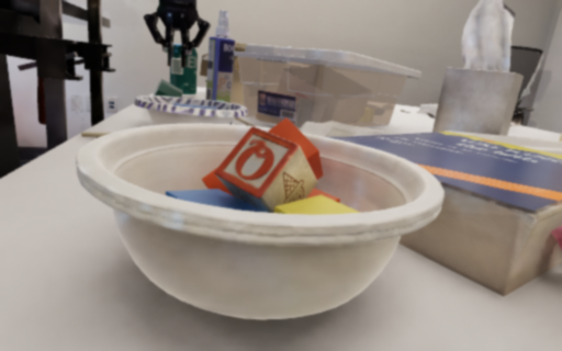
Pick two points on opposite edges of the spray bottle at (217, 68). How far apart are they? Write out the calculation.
True size ~ 4.8 cm
Opposite edges: (207, 68), (232, 69)
Size in the image = sqrt((232 - 207)**2 + (69 - 68)**2) = 25 px
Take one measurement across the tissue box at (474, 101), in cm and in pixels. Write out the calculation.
True size ~ 13.7 cm
Opposite edges: (439, 98), (515, 105)
Size in the image = sqrt((515 - 439)**2 + (105 - 98)**2) = 76 px
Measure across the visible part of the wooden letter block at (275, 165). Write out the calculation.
True size ~ 3.6 cm
Opposite edges: (246, 202), (295, 142)
Size in the image = sqrt((295 - 246)**2 + (202 - 142)**2) = 77 px
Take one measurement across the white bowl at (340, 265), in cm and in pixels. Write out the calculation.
True size ~ 10.3 cm
Opposite edges: (98, 200), (398, 244)
Size in the image = sqrt((398 - 98)**2 + (244 - 200)**2) = 303 px
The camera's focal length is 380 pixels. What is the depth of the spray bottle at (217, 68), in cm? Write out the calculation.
Distance from the camera = focal length * true size / size in the image = 380 * 4.8 / 25 = 73.0 cm
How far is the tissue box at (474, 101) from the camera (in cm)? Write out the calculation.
Distance from the camera = focal length * true size / size in the image = 380 * 13.7 / 76 = 68.5 cm
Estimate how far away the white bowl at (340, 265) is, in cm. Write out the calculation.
Distance from the camera = focal length * true size / size in the image = 380 * 10.3 / 303 = 12.9 cm
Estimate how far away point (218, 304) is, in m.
0.13
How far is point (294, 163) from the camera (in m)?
0.16
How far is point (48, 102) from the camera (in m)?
0.39
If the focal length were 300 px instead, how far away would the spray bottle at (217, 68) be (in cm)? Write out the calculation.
Distance from the camera = focal length * true size / size in the image = 300 * 4.8 / 25 = 57.6 cm
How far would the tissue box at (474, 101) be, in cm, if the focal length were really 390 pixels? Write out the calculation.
Distance from the camera = focal length * true size / size in the image = 390 * 13.7 / 76 = 70.3 cm
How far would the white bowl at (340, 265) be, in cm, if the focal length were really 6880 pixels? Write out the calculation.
Distance from the camera = focal length * true size / size in the image = 6880 * 10.3 / 303 = 233.9 cm
